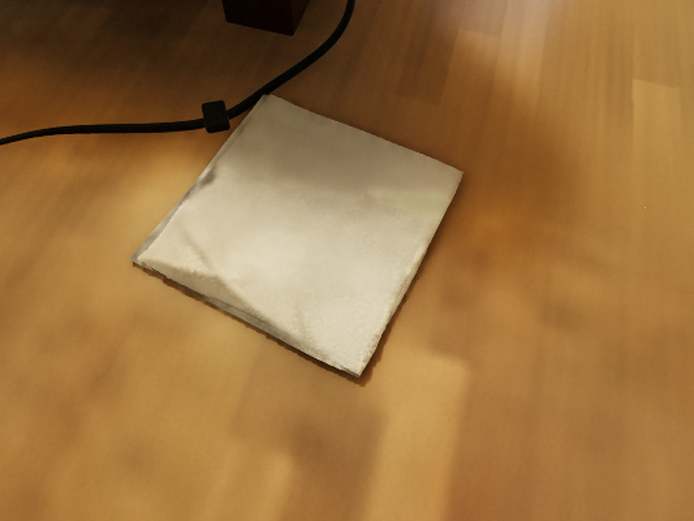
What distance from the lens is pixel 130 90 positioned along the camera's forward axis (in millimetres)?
560

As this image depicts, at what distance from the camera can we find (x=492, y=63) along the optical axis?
0.595 meters

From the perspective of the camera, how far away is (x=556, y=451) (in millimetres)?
392

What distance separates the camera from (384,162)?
0.503m

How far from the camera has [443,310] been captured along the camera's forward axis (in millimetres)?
445

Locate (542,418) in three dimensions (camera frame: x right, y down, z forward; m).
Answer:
(0.170, 0.138, 0.403)

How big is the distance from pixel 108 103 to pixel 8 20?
0.217 metres

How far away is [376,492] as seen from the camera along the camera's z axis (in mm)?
375

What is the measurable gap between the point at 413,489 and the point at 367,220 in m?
0.246

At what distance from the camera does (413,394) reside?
41.0cm

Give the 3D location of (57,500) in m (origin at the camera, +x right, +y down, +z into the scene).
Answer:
(-0.230, 0.191, 0.367)

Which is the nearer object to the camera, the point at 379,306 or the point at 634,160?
the point at 379,306

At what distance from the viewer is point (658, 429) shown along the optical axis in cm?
40.2

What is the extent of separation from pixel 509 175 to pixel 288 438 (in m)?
0.360

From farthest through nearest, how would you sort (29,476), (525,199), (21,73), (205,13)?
1. (205,13)
2. (21,73)
3. (525,199)
4. (29,476)

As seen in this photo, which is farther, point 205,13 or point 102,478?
point 205,13

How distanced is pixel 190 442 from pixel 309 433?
9.9cm
